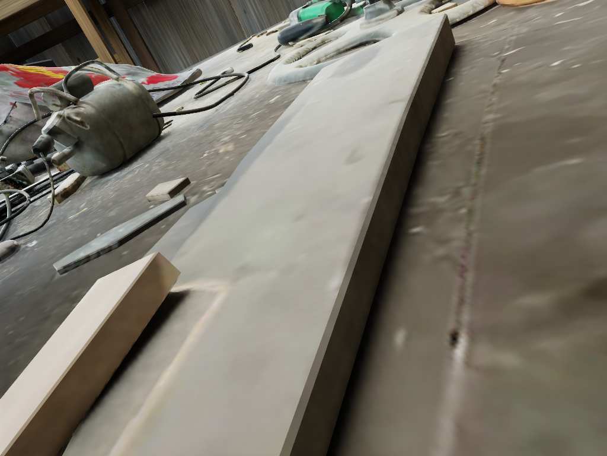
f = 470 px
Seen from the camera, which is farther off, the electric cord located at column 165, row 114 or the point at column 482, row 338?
the electric cord located at column 165, row 114
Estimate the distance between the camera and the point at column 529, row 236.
~204 mm
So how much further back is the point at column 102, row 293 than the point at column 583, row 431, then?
~116 mm
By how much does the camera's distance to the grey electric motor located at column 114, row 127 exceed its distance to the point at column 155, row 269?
~492 mm
